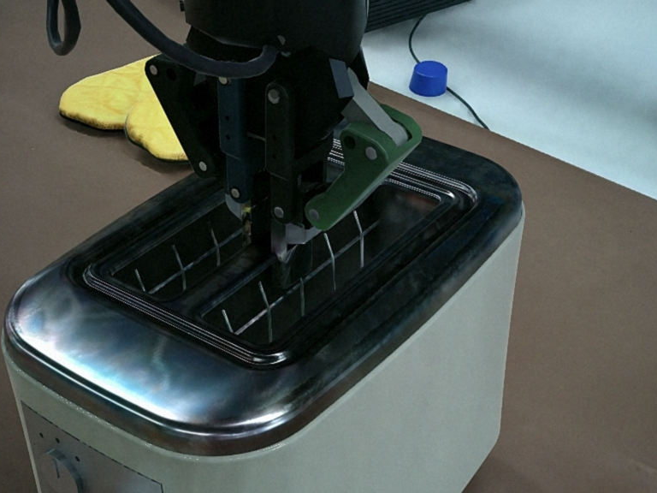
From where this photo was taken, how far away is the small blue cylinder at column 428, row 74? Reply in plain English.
1057 mm or so.
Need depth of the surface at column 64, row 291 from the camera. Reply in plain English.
The depth is 450 mm.
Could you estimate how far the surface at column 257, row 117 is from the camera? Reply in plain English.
Approximately 442 mm.
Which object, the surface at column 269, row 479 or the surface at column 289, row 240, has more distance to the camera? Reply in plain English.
It's the surface at column 289, row 240.
